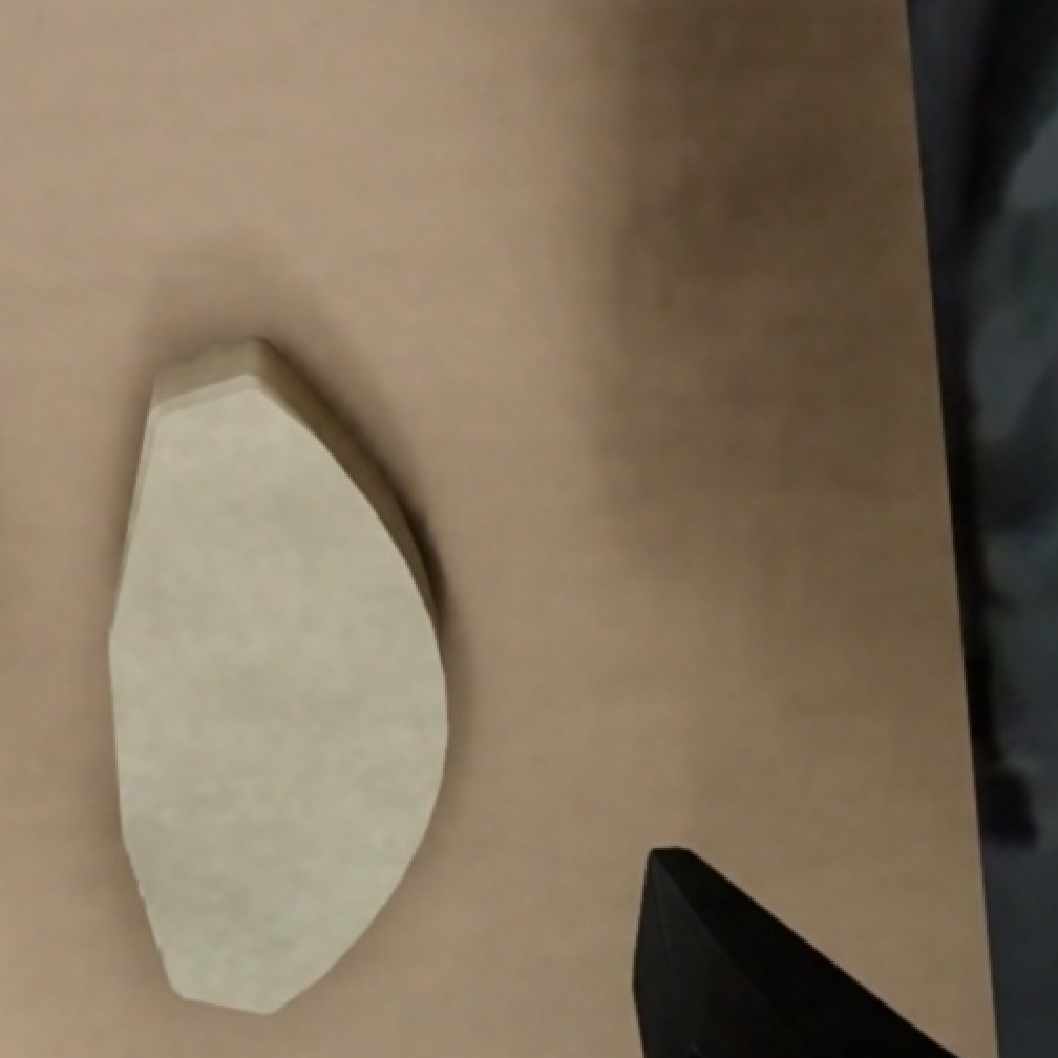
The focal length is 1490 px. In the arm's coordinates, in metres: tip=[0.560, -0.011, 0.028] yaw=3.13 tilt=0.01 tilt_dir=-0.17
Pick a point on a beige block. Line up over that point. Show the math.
Beige block: pixel (339, 735)
Where the gripper would land: (282, 732)
Gap right in the image: about 0.005 m
Gap up in the image: about -0.001 m
Image right, in the arm's axes = (cos(yaw), sin(yaw)) = (cos(3.13), sin(3.13)) = (-1.000, 0.012)
Image up, in the arm's axes = (-sin(yaw), cos(yaw)) = (-0.012, -1.000)
Move = gap right * image right + gap up * image up = 0.005 * (-1.000, 0.012) + (-0.001) * (-0.012, -1.000) = (-0.005, 0.001) m
New position = tip + move = (0.560, -0.011) + (-0.005, 0.001) = (0.555, -0.010) m
Length of the move = sqrt((-0.005)^2 + 0.001^2) = 0.005 m
Lined up to begin with (within 0.02 m)? 0.005 < 0.02, so yes
